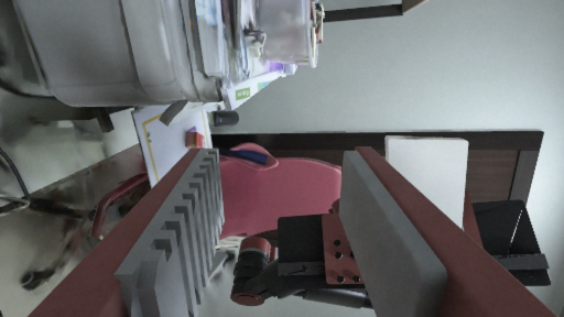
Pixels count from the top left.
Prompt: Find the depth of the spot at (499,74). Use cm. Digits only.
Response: 134.0

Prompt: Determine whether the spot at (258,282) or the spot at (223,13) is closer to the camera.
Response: spot at (223,13)

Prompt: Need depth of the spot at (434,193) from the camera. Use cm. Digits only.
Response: 8.5

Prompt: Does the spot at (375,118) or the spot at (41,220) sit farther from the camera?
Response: spot at (375,118)

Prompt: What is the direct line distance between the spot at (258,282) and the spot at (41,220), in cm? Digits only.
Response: 114.0

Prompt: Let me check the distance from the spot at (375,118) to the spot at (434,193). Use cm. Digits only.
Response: 151.4

